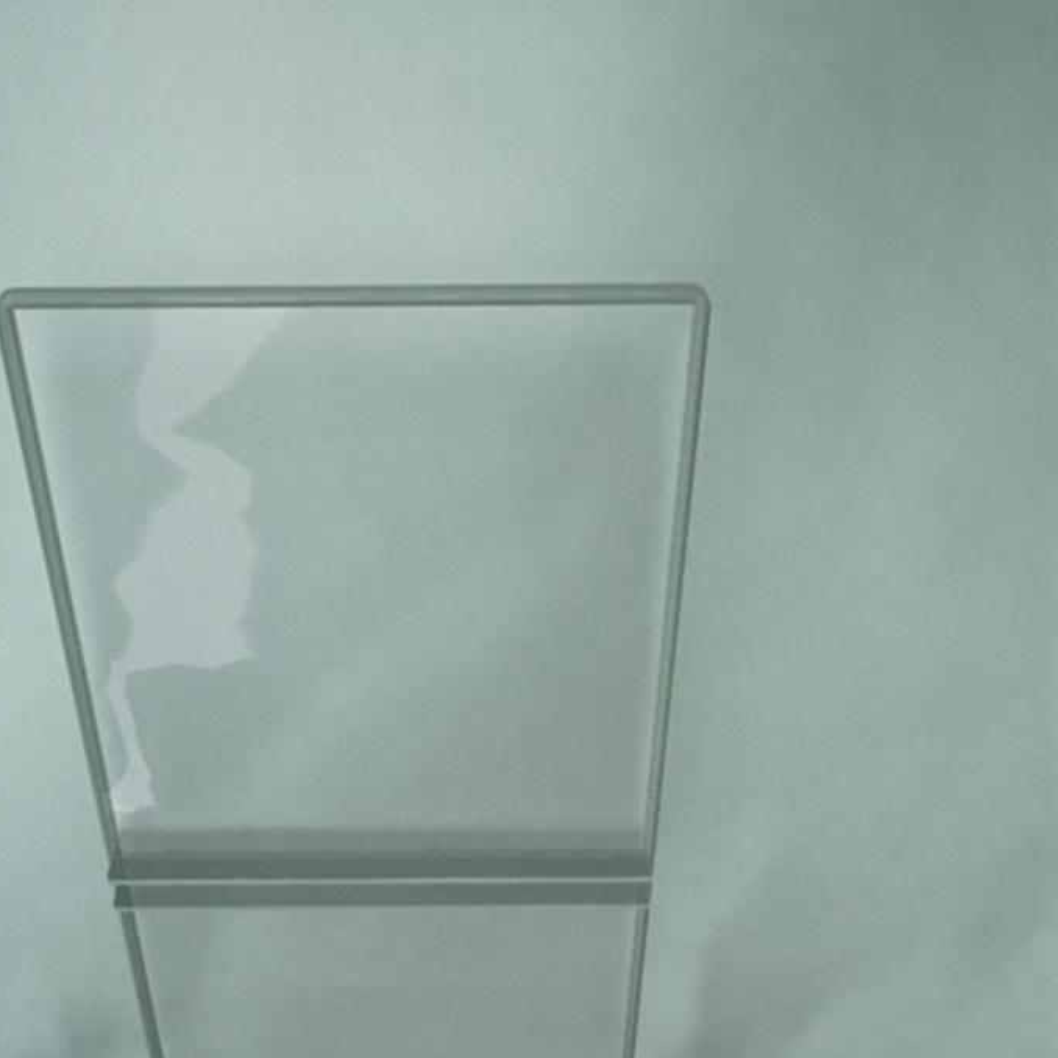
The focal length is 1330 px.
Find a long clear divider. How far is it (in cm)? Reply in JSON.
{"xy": [420, 643], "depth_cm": 10.7}
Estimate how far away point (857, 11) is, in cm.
8.7
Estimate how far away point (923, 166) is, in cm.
9.2
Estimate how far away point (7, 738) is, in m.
0.117
